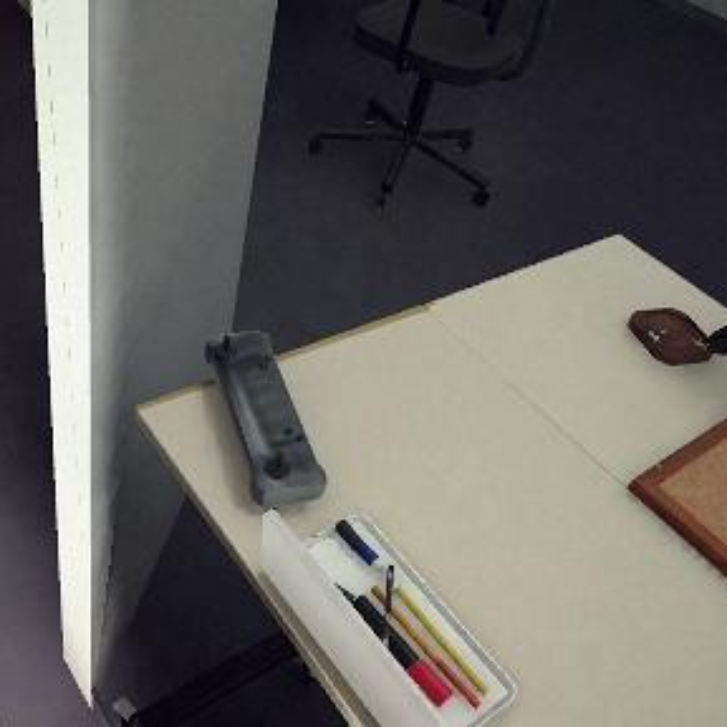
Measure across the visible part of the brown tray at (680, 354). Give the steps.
Actual size ~ 9.5 cm
Edges: (645, 310), (697, 363)
Size in the image = sqrt((697 - 645)**2 + (363 - 310)**2) = 74 px
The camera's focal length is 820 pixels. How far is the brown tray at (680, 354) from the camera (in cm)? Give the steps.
Depth = focal length * actual size / size in the image = 820 * 9.5 / 74 = 105.3 cm
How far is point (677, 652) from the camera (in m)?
0.716
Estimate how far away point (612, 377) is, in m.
0.977
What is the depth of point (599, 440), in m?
0.895
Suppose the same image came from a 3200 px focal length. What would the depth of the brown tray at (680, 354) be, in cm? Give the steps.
Depth = focal length * actual size / size in the image = 3200 * 9.5 / 74 = 410.8 cm
